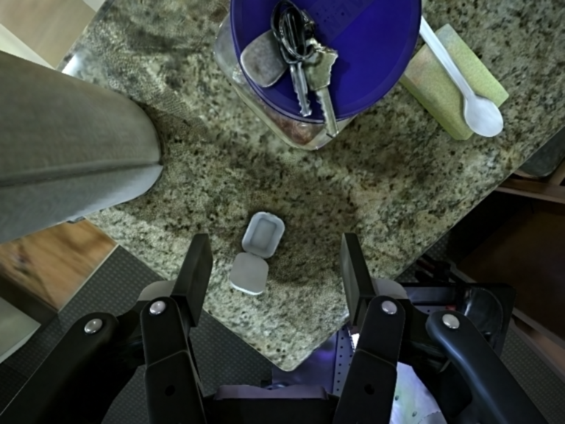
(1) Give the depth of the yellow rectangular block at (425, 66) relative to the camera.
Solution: 30.9 cm
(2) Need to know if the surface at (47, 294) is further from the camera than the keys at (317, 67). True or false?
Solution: true
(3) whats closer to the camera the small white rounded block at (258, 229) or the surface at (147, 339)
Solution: the surface at (147, 339)
